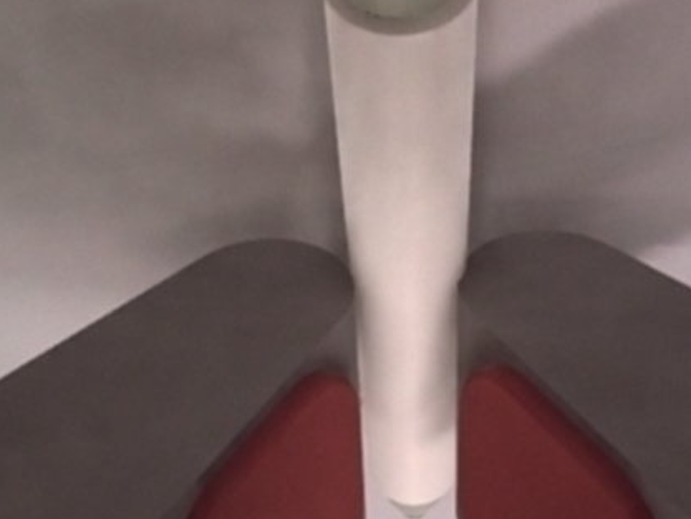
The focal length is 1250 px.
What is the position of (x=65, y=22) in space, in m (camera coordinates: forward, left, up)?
(0.124, 0.028, 0.024)

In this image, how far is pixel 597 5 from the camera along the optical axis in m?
0.122

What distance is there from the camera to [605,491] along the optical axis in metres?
0.109

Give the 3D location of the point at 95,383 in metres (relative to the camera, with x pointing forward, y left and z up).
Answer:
(0.120, 0.024, -0.012)

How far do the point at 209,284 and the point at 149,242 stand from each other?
0.092 ft

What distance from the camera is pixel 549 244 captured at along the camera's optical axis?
0.135m

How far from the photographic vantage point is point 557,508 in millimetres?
117

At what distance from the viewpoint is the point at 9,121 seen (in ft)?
0.451

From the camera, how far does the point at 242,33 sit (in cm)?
12.6

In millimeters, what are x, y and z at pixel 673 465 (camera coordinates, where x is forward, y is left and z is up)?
(108, -28, -18)

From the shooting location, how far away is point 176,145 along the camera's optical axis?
5.54 inches

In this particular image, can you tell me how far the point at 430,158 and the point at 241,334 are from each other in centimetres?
2.9

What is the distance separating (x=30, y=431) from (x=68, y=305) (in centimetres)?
5.7

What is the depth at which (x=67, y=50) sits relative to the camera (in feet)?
0.419

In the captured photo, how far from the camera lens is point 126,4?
4.81 inches

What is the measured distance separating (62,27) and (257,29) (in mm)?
20
